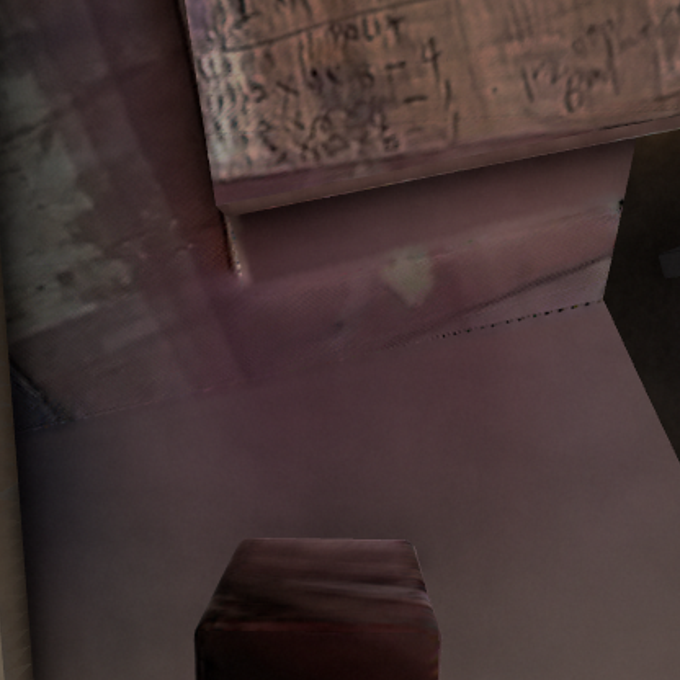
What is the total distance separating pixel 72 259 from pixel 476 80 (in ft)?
0.425

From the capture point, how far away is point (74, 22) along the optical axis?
201 mm

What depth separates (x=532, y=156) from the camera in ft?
0.654

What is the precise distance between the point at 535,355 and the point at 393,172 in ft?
0.238

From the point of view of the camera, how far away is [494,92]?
183 millimetres

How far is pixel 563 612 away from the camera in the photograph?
0.204m

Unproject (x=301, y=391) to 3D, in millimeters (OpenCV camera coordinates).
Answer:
(-12, 18, 203)

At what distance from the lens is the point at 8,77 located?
0.659 feet

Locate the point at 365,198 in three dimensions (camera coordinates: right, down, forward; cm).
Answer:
(0.8, -4.1, 20.2)

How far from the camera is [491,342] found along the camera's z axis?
202mm

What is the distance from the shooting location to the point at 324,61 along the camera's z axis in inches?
7.18

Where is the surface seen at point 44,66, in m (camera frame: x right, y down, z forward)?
(-0.087, -0.078, 0.201)

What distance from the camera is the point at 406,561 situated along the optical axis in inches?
5.39

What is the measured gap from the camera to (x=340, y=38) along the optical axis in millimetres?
182

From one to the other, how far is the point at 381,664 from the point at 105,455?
0.133 meters

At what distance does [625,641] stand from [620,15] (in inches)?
7.61

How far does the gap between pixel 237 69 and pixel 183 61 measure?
2.8 centimetres
